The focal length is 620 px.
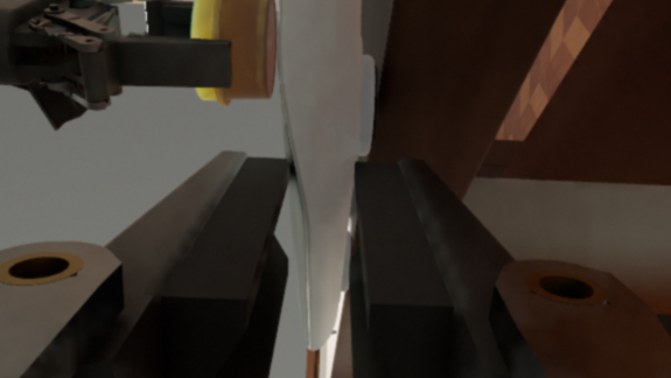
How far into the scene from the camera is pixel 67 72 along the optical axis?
1.085ft

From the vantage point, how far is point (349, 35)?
0.330 ft

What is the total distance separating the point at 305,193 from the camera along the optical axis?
3.80 inches

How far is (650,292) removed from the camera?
23.8 centimetres

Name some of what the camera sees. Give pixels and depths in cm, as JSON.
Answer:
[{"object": "round tub", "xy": [256, 23], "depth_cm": 33.0}]

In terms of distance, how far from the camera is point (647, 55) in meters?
0.31

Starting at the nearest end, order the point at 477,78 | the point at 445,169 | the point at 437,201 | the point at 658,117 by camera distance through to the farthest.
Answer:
1. the point at 437,201
2. the point at 477,78
3. the point at 445,169
4. the point at 658,117

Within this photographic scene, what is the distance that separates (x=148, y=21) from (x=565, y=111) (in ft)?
0.92

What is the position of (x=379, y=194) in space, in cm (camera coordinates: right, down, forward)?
(0.6, 0.1, 8.8)

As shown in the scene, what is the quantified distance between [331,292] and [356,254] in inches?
1.52

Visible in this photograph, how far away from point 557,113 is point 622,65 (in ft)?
0.31

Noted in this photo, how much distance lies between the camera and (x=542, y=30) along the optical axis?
104 millimetres

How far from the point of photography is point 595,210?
25.0cm

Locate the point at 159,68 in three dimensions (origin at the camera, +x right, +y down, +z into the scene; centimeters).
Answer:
(-9.0, -6.2, 31.7)

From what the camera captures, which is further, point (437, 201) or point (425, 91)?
point (425, 91)

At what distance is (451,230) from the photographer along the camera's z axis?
2.81 inches

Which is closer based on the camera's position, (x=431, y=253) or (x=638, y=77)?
(x=431, y=253)
